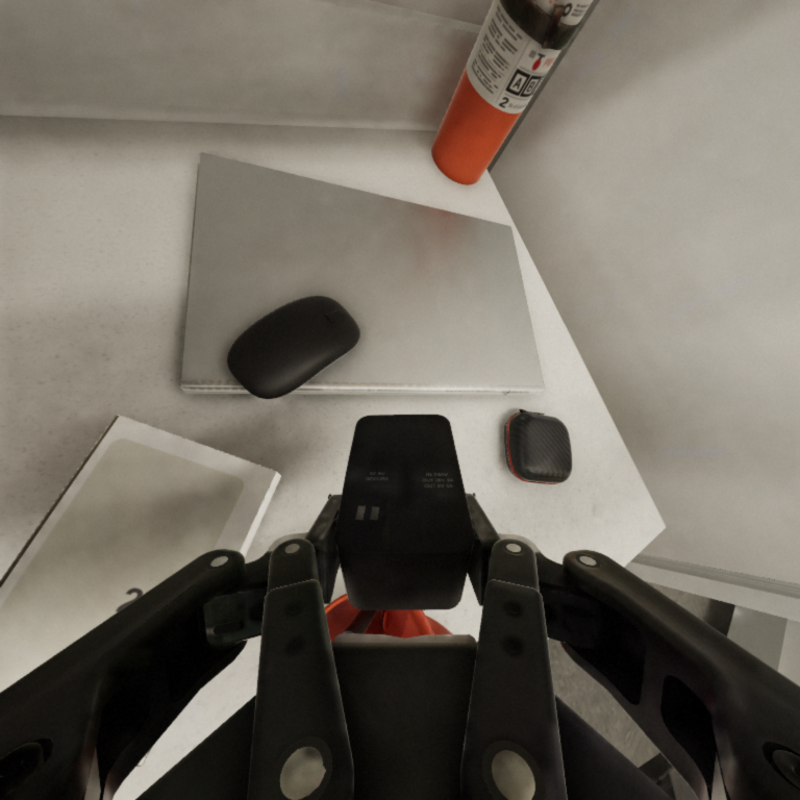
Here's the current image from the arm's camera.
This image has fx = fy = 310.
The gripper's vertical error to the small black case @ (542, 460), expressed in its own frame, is 28 millimetres down.
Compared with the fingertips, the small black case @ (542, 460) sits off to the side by 143 millimetres right.
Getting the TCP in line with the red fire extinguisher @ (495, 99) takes 101 millimetres right and 354 millimetres up.
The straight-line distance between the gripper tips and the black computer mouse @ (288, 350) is 157 millimetres.
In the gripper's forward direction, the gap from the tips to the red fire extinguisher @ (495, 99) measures 227 millimetres.
